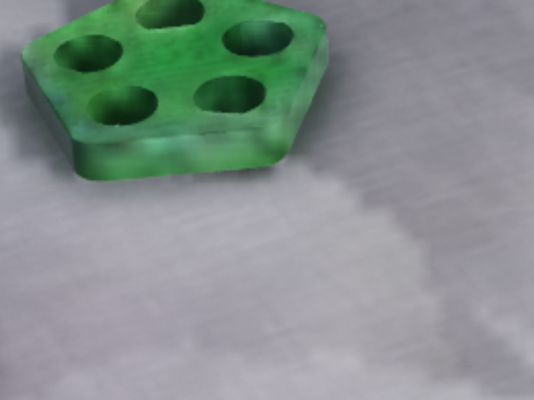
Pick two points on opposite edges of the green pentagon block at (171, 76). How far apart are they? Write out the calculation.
Physical span ≈ 5.3 cm
Endpoints: (24, 90), (328, 62)
Span in pixels = √((328 - 24)² + (90 - 62)²) = 305 px
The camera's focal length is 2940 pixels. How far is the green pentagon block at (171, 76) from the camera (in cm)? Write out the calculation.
Depth = focal length × physical span / span in pixels = 2940 × 5.3 / 305 = 51.1 cm
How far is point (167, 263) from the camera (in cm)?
47.9
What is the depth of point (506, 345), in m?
0.451
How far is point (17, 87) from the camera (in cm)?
52.7
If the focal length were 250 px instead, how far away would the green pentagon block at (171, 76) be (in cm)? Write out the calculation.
Depth = focal length × physical span / span in pixels = 250 × 5.3 / 305 = 4.3 cm
